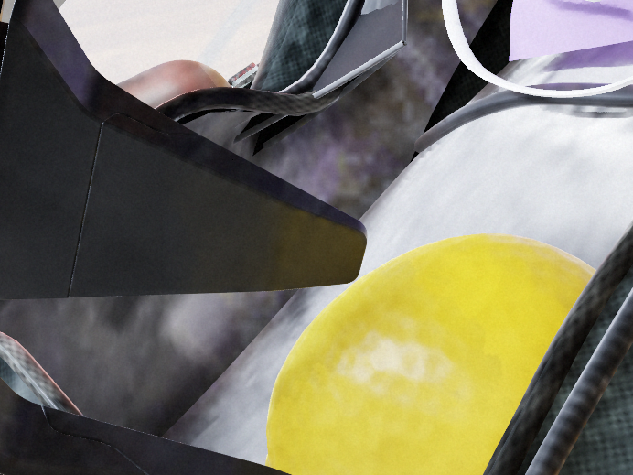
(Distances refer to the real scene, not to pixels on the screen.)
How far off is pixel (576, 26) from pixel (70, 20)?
Roughly 62.4 centimeters.

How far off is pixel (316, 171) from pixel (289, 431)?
Roughly 22.0 centimeters.

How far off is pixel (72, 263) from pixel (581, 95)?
Roughly 10.9 centimeters.

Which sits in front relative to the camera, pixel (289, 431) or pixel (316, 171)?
That would be pixel (289, 431).

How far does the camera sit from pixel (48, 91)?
I'd estimate 48.7 centimeters.

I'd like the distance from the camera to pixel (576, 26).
Estimated at 57.0 centimeters.

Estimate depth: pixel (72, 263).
50.4 centimeters from the camera.

